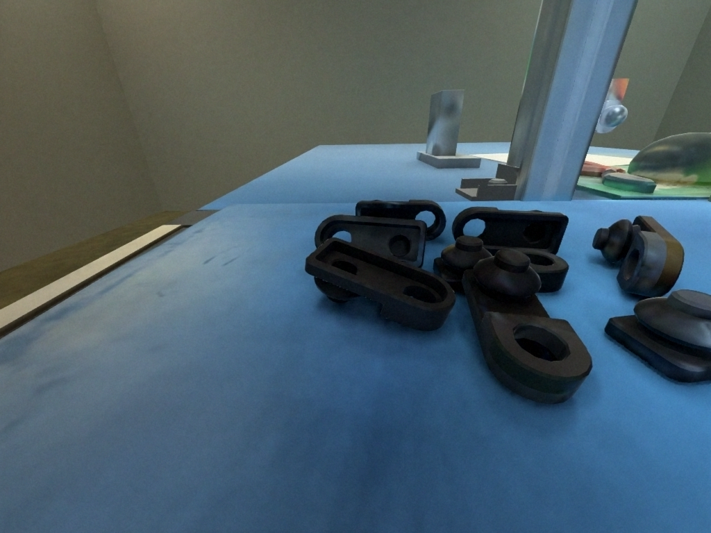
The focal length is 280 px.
- I need the actual distance from point (535,224) to the black bracket at pixel (375,270), not the on-screen one.
- 9.1 centimeters.
- I need the actual distance from the red handled pliers at pixel (612,174) to the grey metal fixture at pixel (446,152), not the on-screen one.
- 22.5 centimeters.
- I need the actual distance from point (413,280) to the green mat at pixel (698,193), not the on-screen one.
- 31.0 centimeters.
- I need the actual distance from point (499,279) to point (655,366), not the on-screen one.
- 4.0 centimeters.
